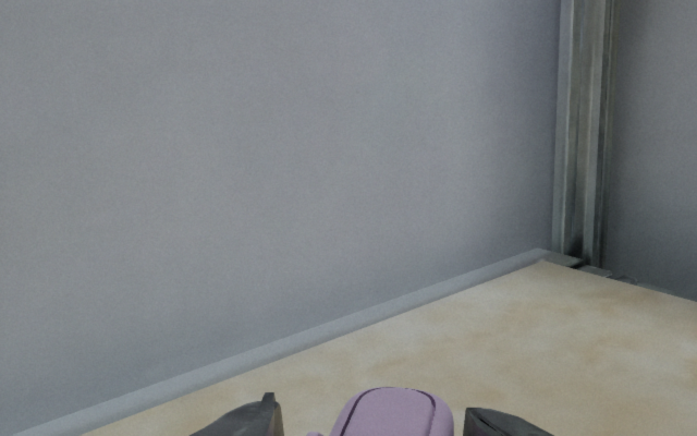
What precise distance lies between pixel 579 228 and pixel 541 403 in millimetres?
252

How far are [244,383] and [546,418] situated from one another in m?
0.142

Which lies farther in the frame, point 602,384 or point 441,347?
point 441,347

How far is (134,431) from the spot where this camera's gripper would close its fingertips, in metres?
0.282

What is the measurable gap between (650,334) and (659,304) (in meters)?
0.046

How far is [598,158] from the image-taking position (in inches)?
23.46

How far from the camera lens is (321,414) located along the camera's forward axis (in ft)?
1.197

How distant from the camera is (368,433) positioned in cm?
9.2

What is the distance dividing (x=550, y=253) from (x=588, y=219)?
36 millimetres

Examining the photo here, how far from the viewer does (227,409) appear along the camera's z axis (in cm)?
37.2

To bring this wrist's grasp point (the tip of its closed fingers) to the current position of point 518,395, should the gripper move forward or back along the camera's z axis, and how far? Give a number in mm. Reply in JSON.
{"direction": "forward", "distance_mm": 278}

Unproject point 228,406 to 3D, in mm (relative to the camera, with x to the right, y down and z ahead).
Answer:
(-55, 86, 375)

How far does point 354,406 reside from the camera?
0.329ft

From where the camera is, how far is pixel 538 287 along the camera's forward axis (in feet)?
1.677

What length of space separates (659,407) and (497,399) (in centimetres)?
7.1

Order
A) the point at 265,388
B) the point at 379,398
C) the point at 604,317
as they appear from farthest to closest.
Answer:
the point at 604,317
the point at 265,388
the point at 379,398

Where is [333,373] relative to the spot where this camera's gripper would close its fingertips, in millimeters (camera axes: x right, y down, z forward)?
(-10, 56, 304)

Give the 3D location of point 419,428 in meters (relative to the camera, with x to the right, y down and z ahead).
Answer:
(0.008, 0.024, 0.093)

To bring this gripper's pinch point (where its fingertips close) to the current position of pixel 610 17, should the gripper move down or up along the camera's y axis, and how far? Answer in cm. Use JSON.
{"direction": "up", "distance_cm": 15.9}

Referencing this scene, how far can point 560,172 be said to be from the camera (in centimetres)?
59.8

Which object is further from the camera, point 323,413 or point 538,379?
point 538,379

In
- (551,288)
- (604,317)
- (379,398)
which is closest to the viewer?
(379,398)

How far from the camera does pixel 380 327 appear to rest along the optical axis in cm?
45.7

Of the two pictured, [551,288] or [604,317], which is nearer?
[604,317]

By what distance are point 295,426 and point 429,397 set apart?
0.869 ft

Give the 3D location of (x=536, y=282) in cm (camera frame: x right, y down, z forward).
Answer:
(11.9, 4.1, 51.9)

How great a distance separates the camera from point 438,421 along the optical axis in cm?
9.6
